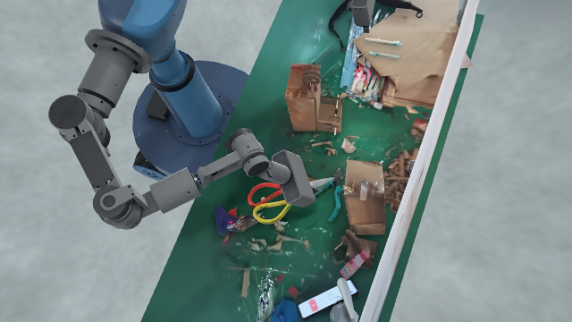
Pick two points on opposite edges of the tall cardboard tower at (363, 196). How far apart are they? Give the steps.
Actual size ≈ 9.1 cm
Edges: (344, 198), (384, 194)
Size in pixels = √((384 - 344)² + (198 - 194)²) = 40 px
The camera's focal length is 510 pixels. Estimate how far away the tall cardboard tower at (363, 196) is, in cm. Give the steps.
Distance = focal length × actual size / size in pixels = 510 × 9.1 / 40 = 116.0 cm
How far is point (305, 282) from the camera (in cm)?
140.6
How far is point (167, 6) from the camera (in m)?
1.21
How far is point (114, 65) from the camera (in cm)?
120.0
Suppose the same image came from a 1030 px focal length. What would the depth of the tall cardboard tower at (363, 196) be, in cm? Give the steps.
Distance = focal length × actual size / size in pixels = 1030 × 9.1 / 40 = 234.3 cm
